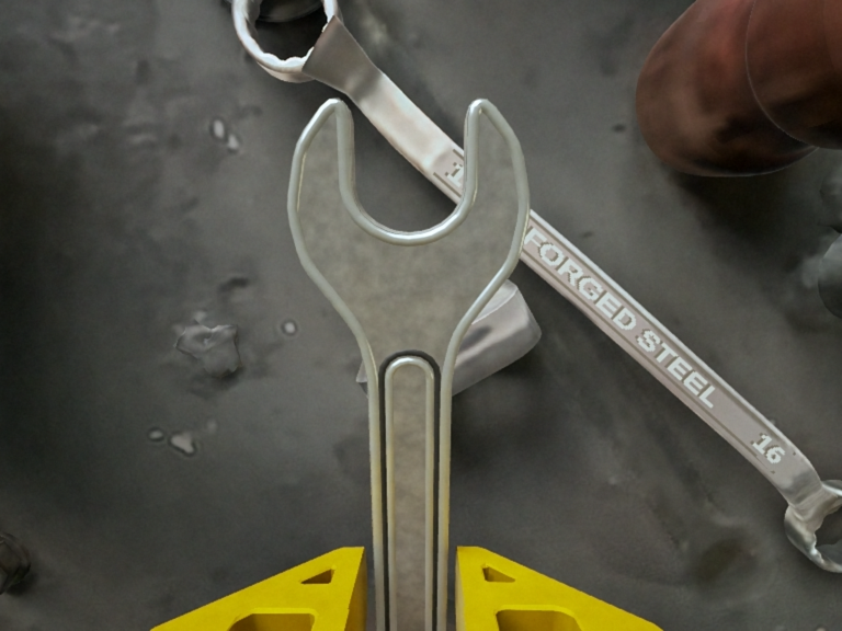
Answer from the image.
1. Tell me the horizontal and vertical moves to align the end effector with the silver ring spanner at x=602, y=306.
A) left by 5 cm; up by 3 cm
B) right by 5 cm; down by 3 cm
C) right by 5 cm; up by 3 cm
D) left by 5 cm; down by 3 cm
C
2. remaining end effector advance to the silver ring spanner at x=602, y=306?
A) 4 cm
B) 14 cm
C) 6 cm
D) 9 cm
C
